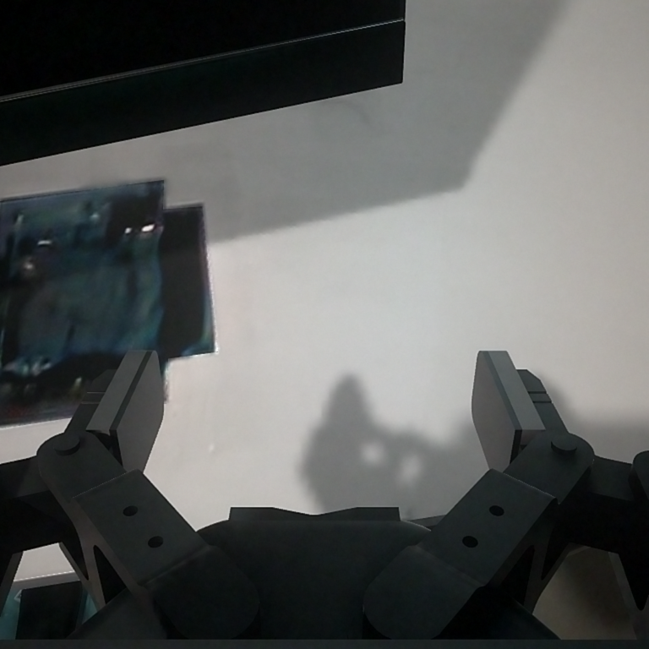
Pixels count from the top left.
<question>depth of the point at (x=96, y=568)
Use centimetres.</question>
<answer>11.6 centimetres.</answer>
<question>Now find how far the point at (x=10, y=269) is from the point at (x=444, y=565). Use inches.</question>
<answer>14.2 inches.</answer>
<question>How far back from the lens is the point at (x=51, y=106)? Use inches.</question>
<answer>8.9 inches.</answer>
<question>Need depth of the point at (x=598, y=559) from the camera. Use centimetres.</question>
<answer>101.9 centimetres.</answer>
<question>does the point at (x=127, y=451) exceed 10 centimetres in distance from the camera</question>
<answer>Yes.</answer>
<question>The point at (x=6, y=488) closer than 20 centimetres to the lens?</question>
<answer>Yes.</answer>
